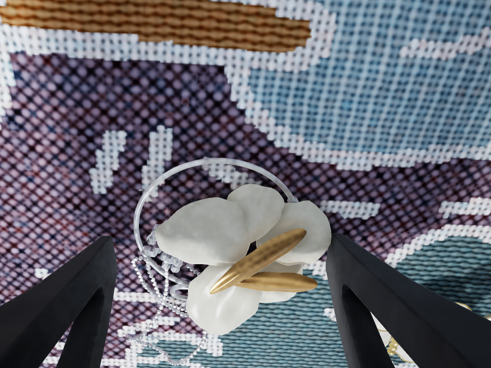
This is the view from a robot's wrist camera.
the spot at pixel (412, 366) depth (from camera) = 15.7 centimetres
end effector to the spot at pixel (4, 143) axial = 0.7 centimetres
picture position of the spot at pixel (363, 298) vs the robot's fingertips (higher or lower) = Lower
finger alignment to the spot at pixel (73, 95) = Left: 3.9 centimetres, up: 4.8 centimetres
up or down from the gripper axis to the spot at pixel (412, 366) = Down
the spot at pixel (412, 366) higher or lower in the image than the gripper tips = Lower
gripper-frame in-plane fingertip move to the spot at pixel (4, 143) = Left: 6.0 centimetres, up: 3.4 centimetres
